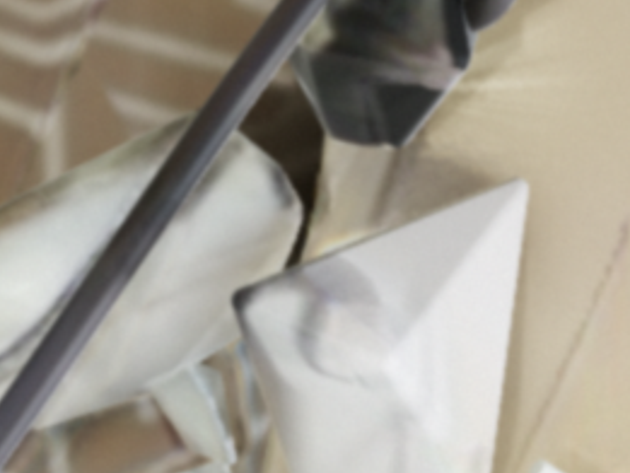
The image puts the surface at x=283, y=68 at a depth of 103.9 centimetres.
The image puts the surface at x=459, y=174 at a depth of 100.3 centimetres.
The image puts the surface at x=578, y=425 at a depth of 98.5 centimetres.
